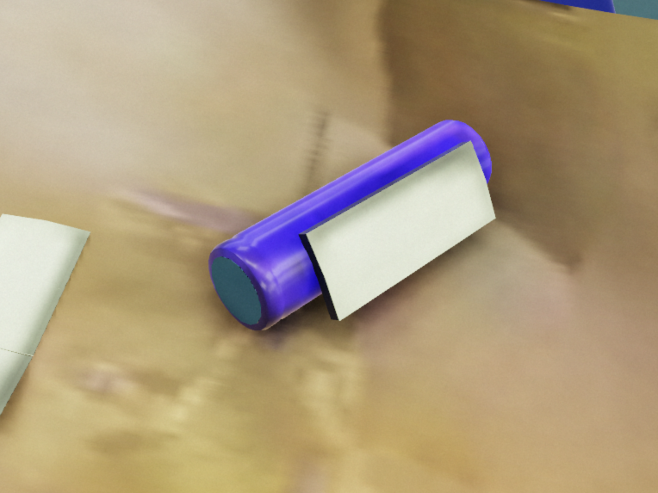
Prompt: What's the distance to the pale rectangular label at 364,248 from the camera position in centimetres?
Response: 17.7 cm

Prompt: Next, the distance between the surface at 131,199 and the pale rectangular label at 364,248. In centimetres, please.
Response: 5.6 cm

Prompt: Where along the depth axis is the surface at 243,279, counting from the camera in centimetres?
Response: 16.9 cm

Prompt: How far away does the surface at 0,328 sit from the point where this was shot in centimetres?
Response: 17.2 cm

